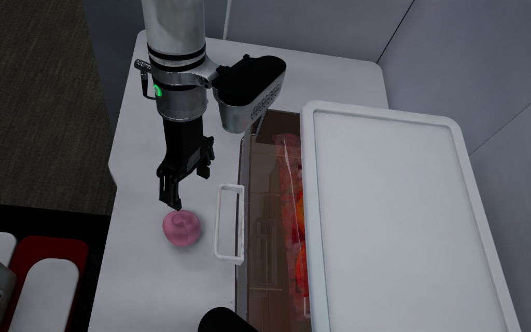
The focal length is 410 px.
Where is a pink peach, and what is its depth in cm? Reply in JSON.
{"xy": [179, 223], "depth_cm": 70.4}
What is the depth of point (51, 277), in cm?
106.1
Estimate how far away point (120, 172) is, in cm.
77.5
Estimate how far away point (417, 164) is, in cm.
54.7
